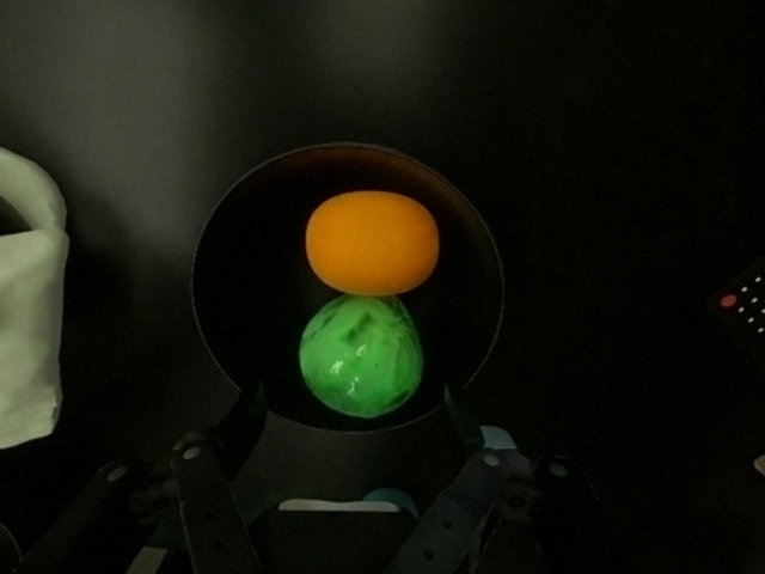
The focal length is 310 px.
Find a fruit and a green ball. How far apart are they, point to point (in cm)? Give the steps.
Fruit: pixel (381, 224), depth ≈ 14.6 cm
Green ball: pixel (368, 376), depth ≈ 16.1 cm
Offset across the image ≈ 7.6 cm
Depth offset = 16.1 − 14.6 = 1.5 cm
Straight-line distance = √(offset across the image² + depth offset²) = √(7.6² + 1.5²) = 7.7 cm
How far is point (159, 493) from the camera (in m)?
0.10
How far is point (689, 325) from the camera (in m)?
0.25
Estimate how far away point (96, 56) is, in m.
0.19
